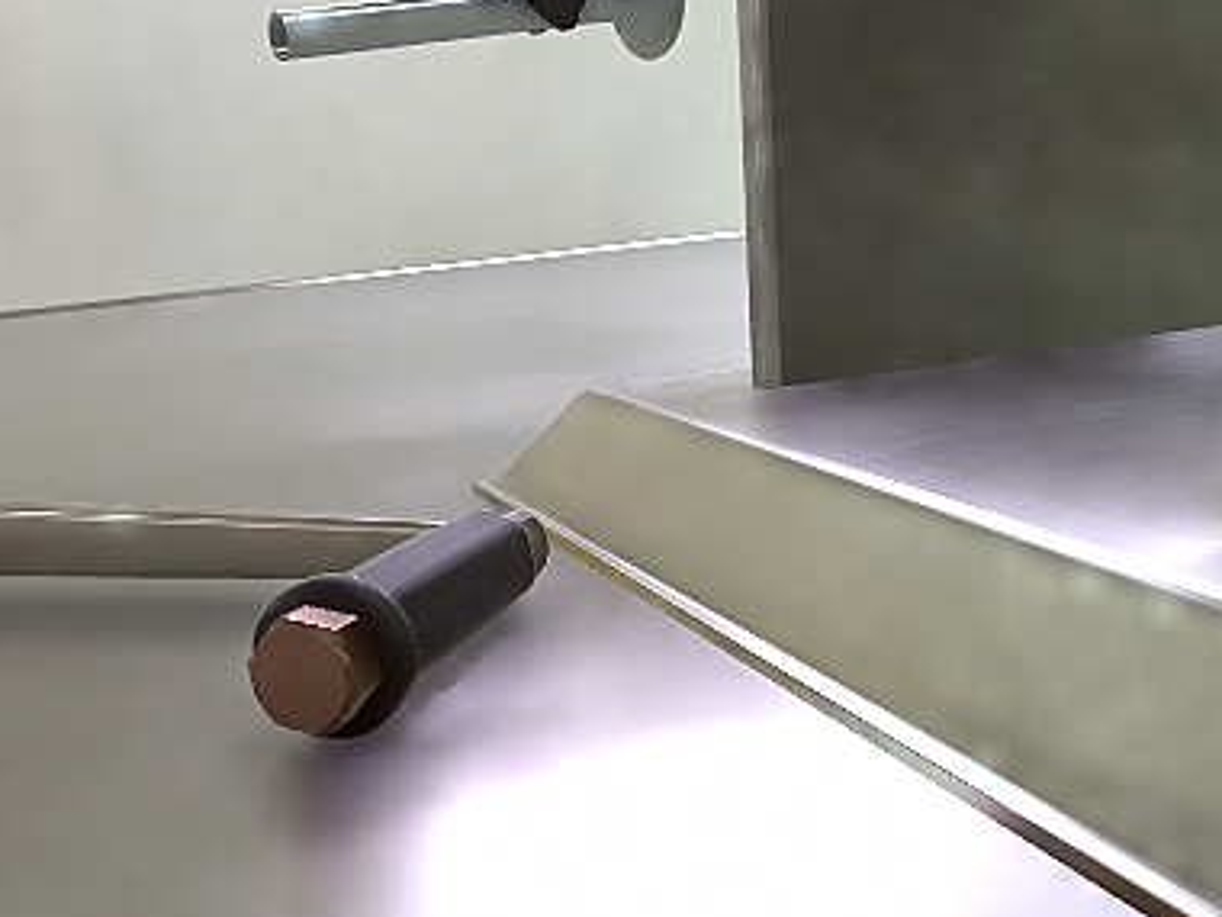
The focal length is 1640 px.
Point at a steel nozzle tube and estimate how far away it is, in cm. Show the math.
Location: (461, 20)
Edges: (270, 36), (530, 9)
Size in pixels = √((530 - 270)² + (36 - 9)²) = 261 px
True size ≈ 10.4 cm
Depth = focal length · true size / size in pixels = 1640 · 10.4 / 261 = 65.3 cm
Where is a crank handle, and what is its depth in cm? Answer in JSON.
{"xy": [342, 609], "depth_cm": 23.7}
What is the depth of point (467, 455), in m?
0.468
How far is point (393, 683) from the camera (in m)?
0.238
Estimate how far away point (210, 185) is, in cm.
189.5
